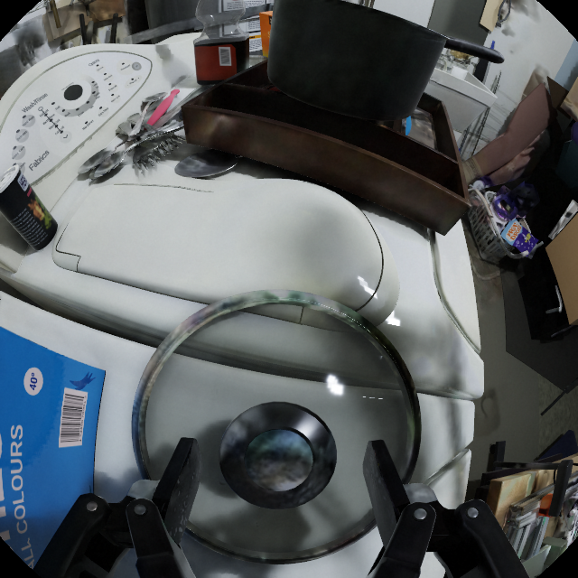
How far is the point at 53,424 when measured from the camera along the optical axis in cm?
9.3

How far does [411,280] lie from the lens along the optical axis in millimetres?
198

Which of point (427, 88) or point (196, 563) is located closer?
point (196, 563)

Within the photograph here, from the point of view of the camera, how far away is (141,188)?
8.83 inches

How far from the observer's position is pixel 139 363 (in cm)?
16.2

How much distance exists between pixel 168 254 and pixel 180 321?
0.056 metres

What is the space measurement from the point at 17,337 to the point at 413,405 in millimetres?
231

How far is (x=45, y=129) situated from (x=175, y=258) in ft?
0.923

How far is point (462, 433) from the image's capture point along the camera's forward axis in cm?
20.2

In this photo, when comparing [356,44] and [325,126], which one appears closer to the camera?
[356,44]

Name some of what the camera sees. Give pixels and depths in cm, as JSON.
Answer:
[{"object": "metal spoon", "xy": [210, 166], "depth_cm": 24.4}, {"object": "gray saucepan", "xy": [397, 67], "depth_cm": 15.8}]

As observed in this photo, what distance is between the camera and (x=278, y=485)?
9.1 cm

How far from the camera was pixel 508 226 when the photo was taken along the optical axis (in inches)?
44.11

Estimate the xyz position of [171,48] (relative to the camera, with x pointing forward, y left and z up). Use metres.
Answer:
(0.336, 0.242, 0.494)

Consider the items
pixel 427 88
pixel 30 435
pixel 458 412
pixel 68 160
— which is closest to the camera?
pixel 30 435

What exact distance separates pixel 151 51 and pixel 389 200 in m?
0.513

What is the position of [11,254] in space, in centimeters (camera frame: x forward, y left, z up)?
(17.2, 31.0, 3.9)

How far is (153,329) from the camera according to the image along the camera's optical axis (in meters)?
0.178
